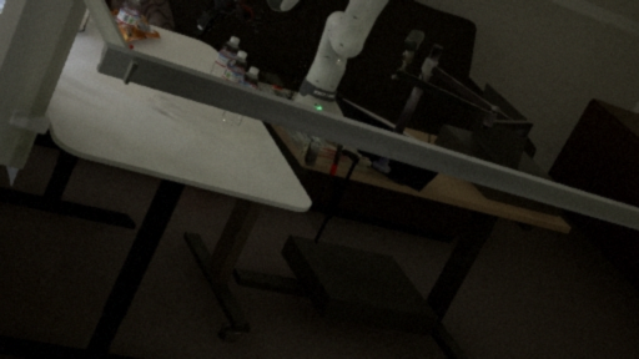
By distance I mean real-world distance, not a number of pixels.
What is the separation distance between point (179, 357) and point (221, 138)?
0.766m

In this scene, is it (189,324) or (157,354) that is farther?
(189,324)

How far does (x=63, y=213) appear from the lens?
4375 millimetres

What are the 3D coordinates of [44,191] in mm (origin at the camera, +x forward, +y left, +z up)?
(4489, 1035, -45)

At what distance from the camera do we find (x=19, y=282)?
386.8 cm

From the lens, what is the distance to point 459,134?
4646 millimetres

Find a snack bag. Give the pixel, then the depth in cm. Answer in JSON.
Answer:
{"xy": [145, 30], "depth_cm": 417.4}

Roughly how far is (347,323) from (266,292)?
13.59 inches

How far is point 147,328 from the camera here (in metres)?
3.968

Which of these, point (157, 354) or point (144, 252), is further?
point (157, 354)

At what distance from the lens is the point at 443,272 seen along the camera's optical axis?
4.821 m

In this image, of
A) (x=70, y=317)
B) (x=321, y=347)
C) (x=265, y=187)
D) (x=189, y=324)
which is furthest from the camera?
(x=321, y=347)

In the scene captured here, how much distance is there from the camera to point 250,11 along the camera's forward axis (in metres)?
3.741

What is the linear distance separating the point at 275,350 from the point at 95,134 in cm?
127.9

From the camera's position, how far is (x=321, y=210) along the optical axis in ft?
18.004

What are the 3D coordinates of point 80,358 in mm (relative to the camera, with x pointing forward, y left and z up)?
(3594, 720, -539)

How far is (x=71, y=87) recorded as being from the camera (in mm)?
3475

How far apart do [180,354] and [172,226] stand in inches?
35.15
